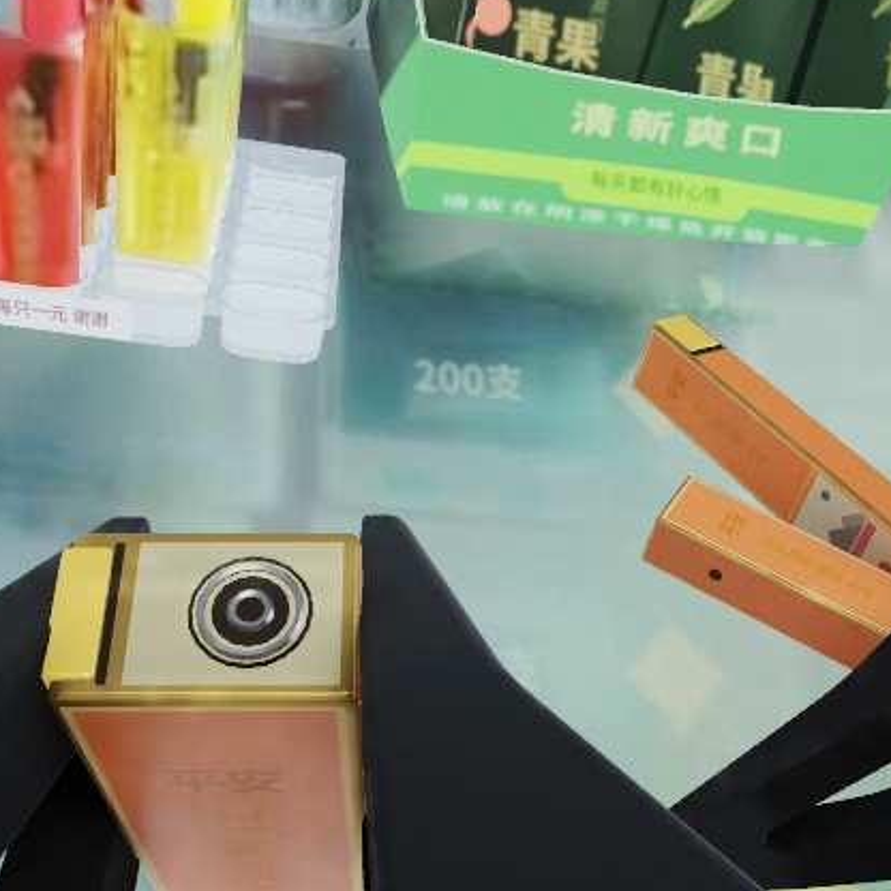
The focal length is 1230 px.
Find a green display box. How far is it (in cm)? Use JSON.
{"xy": [795, 161], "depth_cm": 33.4}
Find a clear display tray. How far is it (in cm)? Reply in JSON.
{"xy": [283, 228], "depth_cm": 29.8}
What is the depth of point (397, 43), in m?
0.343
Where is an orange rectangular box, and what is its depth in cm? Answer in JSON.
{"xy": [223, 699], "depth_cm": 6.9}
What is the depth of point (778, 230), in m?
0.349
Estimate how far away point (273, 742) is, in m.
0.073
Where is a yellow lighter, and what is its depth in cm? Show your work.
Pixel: (172, 125)
Opposite edges: (117, 89), (226, 99)
Apparent size = √((226 − 117)² + (99 − 89)²) = 109 px
Actual size ≈ 2.2 cm
Distance from the camera = focal length × actual size / apparent size = 1230 × 2.2 / 109 = 24.8 cm
